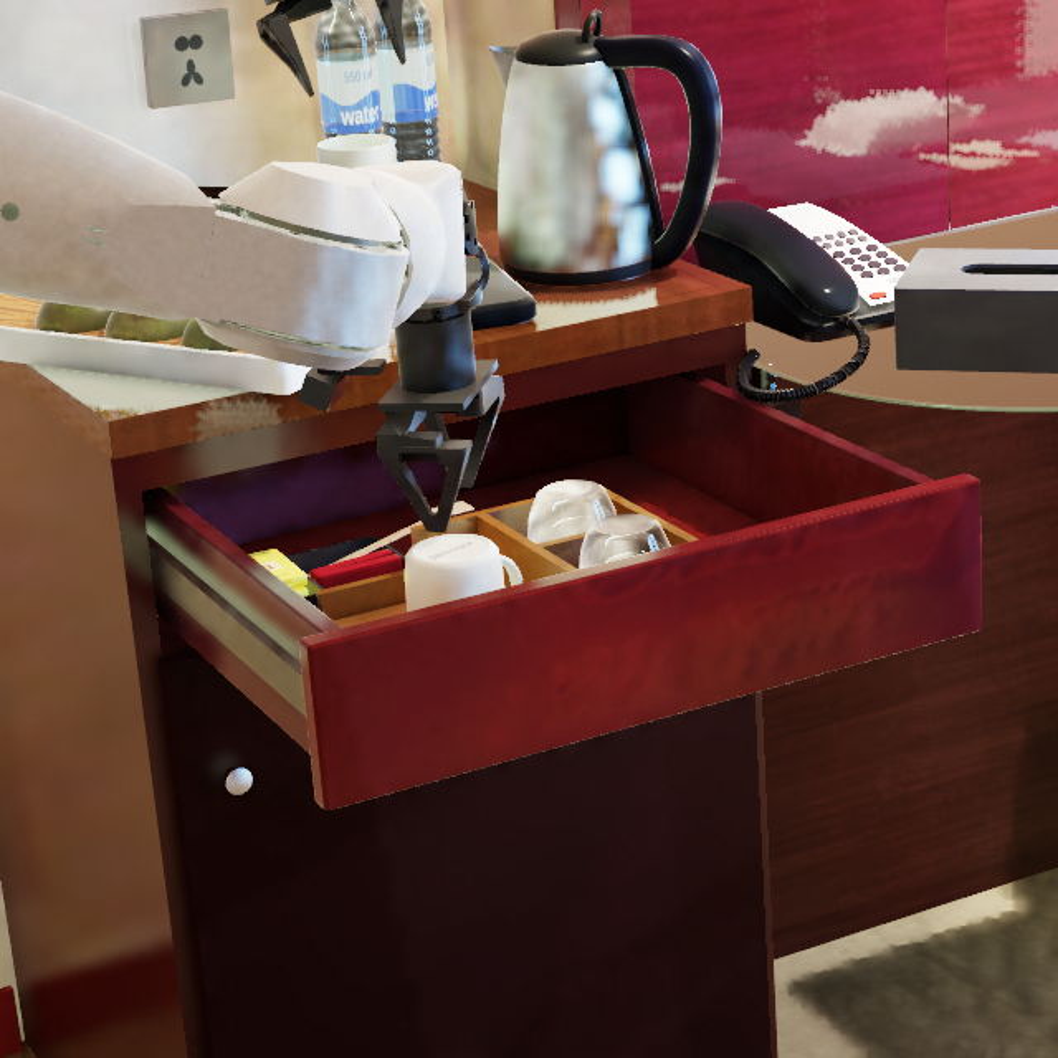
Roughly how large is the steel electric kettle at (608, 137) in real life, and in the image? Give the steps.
Actual size ≈ 21.7 cm
Opposite edges: (603, 34), (615, 282)
Apparent size = √((615 − 603)² + (282 − 34)²) = 248 px
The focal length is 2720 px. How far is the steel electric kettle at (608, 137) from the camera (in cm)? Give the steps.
Distance = focal length × actual size / apparent size = 2720 × 21.7 / 248 = 238.0 cm
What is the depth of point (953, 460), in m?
2.922
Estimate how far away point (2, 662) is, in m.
2.656
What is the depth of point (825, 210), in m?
2.644
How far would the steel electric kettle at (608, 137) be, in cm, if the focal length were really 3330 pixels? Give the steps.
Distance = focal length × actual size / apparent size = 3330 × 21.7 / 248 = 291.4 cm
